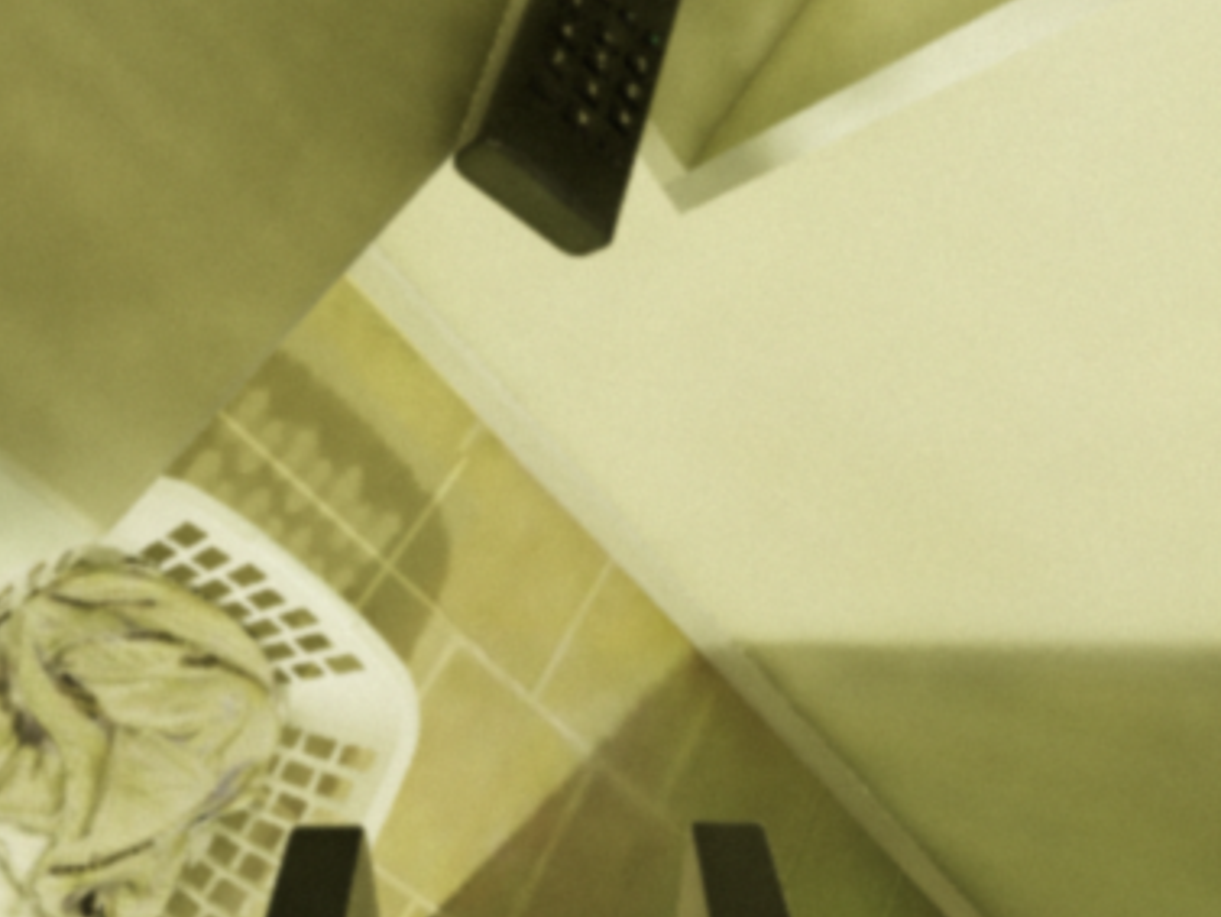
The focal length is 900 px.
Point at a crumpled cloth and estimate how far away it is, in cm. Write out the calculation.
Location: (189, 727)
Endpoints: (19, 678), (216, 831)
Apparent size = √((216 − 19)² + (831 − 678)²) = 249 px
True size ≈ 25.0 cm
Depth = focal length × true size / apparent size = 900 × 25.0 / 249 = 90.4 cm
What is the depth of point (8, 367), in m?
0.20
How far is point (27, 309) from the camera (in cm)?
19.9
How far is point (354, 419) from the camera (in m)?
1.14
